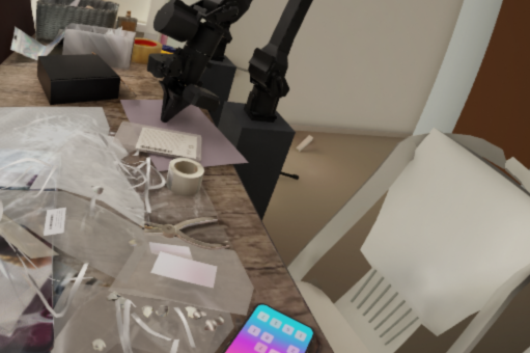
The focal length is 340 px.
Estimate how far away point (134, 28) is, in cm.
106.6
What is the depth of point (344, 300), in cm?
70.4
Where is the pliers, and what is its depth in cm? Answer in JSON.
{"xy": [155, 228], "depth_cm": 39.7}
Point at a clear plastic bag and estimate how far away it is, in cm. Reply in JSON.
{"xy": [141, 133], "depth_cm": 58.4}
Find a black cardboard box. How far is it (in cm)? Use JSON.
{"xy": [70, 83], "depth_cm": 60.5}
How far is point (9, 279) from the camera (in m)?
0.243
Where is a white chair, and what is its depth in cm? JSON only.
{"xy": [485, 246], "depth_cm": 52.8}
